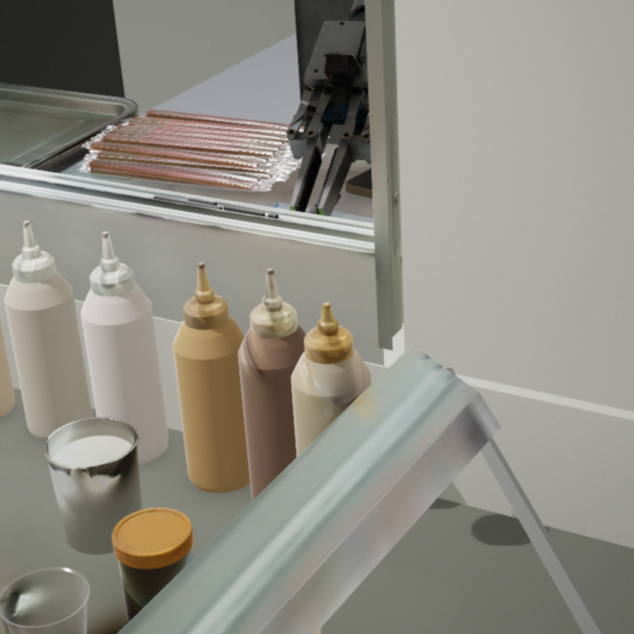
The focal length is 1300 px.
Of the white nozzle squeeze bottle near (49, 348) and the chopstick packet near (153, 161), which one is farther from the camera? Answer: chopstick packet
Of the point at (352, 68) and the point at (226, 272), which one is farther from the camera? Answer: point at (352, 68)
Of the point at (304, 262) and the point at (347, 43), which one is farther from the camera? Answer: point at (347, 43)
